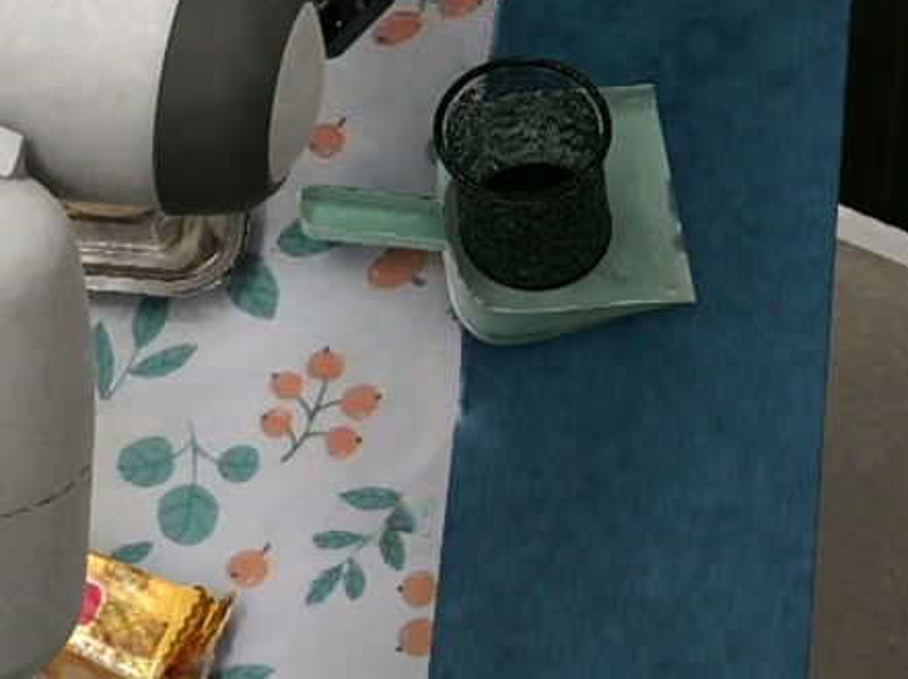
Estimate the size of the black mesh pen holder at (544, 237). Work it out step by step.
Actual size ≈ 12.8 cm
Edges: (521, 56), (521, 290)
Apparent size = 290 − 56 = 234 px
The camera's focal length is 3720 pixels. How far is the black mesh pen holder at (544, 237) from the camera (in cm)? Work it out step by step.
Depth = focal length × actual size / apparent size = 3720 × 12.8 / 234 = 203.5 cm
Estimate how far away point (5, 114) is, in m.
1.31
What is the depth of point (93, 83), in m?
1.30
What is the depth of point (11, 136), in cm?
130.9
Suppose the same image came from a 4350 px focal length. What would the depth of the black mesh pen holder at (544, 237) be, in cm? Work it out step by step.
Depth = focal length × actual size / apparent size = 4350 × 12.8 / 234 = 237.9 cm
